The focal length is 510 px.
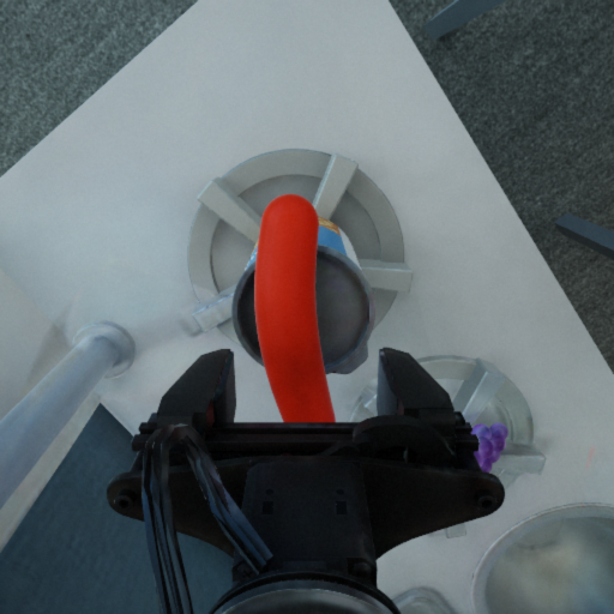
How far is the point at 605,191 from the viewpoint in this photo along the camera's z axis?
31.54 inches

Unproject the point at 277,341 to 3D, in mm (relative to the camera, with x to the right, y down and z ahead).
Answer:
(-11, 13, 201)

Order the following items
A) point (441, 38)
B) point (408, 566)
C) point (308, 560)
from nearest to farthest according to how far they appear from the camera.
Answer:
point (308, 560), point (408, 566), point (441, 38)

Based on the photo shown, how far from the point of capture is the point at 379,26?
10.85 inches

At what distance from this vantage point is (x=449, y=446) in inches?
5.61

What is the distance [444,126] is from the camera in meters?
0.293

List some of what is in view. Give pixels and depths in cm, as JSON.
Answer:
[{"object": "red sausage", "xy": [292, 265], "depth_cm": 19.2}]

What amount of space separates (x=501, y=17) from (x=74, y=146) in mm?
666

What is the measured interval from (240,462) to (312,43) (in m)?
0.236

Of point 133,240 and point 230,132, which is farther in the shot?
point 133,240

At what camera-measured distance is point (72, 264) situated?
318 millimetres

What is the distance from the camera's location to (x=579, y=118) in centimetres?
76.4

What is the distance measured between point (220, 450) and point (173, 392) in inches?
0.91

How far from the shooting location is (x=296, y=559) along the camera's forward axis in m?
0.098

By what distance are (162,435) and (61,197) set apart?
25.7cm

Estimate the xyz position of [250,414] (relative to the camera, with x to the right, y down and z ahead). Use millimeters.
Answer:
(-39, 74, 355)

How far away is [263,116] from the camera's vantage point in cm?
29.0
